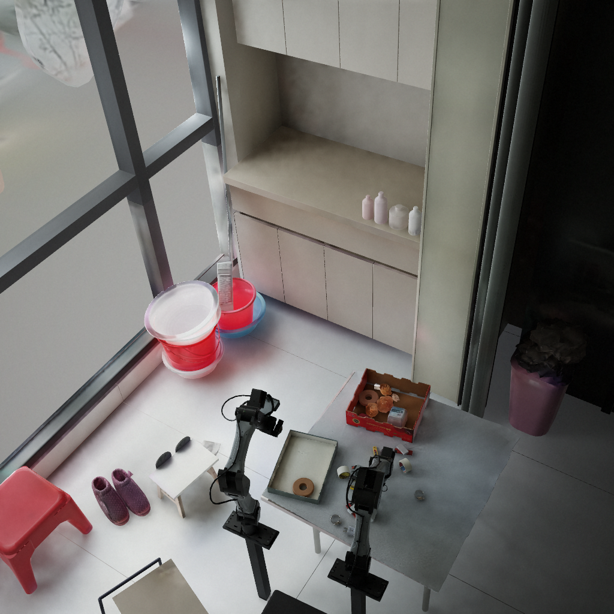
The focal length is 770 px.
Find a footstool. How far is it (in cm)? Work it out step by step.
Location: (190, 466)
Edge pixels: (167, 496), (207, 449)
Apparent span = sqrt((207 - 167)^2 + (496 - 449)^2) = 62 px
True span ≈ 28.8 cm
Depth = focal length * true span / apparent span = 770 * 28.8 / 62 = 357.7 cm
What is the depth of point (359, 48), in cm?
342.7
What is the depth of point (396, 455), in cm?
320.1
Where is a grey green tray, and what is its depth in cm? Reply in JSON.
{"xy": [295, 464], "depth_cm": 318.4}
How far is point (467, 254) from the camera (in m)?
3.37
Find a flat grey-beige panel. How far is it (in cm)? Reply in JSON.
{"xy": [153, 593], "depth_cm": 304.9}
